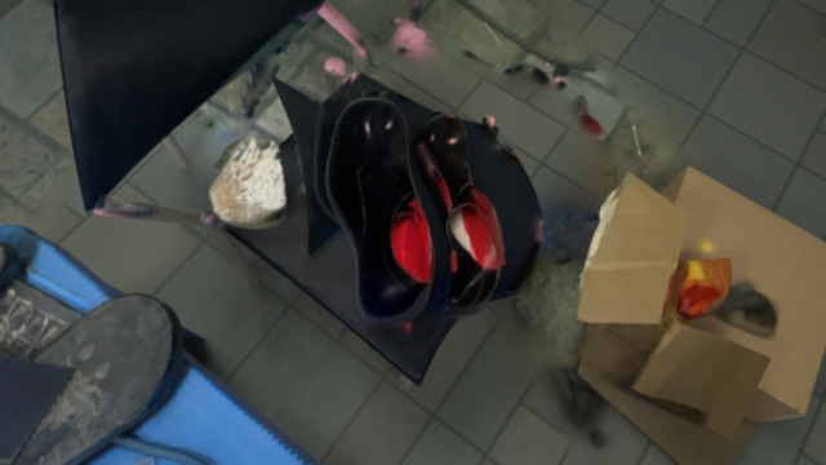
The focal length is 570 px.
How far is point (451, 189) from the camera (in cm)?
66.1
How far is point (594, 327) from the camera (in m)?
0.944
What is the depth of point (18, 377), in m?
0.420
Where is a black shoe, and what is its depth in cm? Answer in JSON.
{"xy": [382, 240], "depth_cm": 61.3}
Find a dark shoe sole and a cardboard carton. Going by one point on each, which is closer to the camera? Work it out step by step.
Dark shoe sole: pixel (111, 345), depth ~ 43.4 cm
Cardboard carton: pixel (696, 375), depth ~ 73.6 cm
Depths: 43.4 < 73.6
Closer to the camera: dark shoe sole
